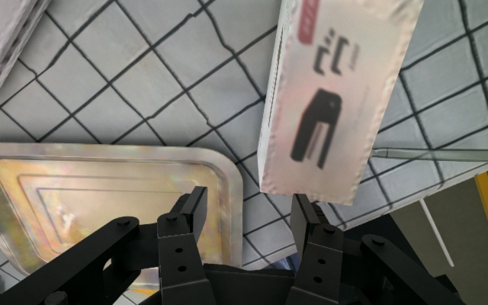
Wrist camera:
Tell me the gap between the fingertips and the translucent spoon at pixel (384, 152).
12.8 centimetres
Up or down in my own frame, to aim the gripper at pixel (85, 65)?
Up
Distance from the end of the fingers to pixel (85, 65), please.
16.7 centimetres
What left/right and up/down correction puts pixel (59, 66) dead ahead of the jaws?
Left: 14.9 centimetres, up: 8.4 centimetres
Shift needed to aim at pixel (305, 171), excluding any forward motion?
Right: 3.6 centimetres, up: 1.7 centimetres
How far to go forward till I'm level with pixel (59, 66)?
6.7 centimetres
